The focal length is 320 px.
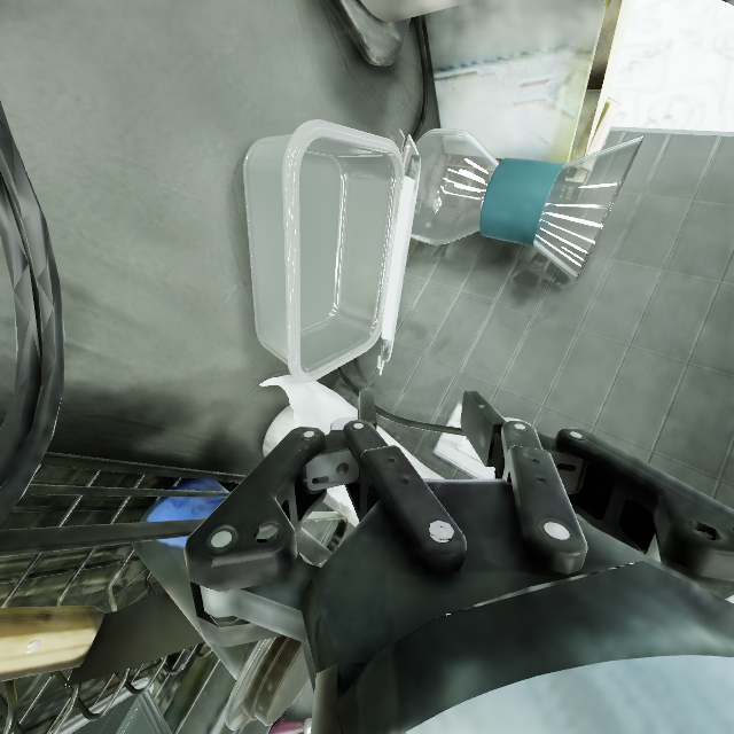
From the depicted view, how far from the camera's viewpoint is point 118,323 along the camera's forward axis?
0.636 ft

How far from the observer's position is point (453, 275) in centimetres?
43.2

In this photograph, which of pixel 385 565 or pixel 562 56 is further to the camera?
pixel 562 56

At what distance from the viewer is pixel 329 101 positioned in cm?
25.4

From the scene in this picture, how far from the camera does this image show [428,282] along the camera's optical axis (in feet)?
1.449

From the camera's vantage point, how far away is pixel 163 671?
301mm

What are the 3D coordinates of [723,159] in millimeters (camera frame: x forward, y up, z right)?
(366, 239, 411)

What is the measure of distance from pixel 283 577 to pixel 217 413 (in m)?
0.242

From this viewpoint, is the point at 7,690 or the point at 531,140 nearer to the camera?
the point at 7,690

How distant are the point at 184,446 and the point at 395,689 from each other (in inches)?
11.12

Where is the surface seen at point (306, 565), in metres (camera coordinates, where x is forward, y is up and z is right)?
(0.074, -0.047, -0.014)

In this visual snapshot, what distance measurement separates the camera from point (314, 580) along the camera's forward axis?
6.5 centimetres

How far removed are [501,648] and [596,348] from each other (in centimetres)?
39.2

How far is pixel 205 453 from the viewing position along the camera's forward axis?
29.2cm

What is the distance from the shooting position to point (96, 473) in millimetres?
171

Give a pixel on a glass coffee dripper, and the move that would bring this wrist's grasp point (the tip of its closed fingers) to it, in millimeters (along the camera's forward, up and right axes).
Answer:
[470, 178], offset (172, 224, 86)

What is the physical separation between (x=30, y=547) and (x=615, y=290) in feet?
1.575

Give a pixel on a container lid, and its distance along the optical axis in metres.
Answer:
(408, 151), 0.285 metres

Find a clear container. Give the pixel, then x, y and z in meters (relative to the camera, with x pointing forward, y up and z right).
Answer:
[332, 176], at (0.277, 0.167, -0.031)

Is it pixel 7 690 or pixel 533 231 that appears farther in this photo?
pixel 533 231
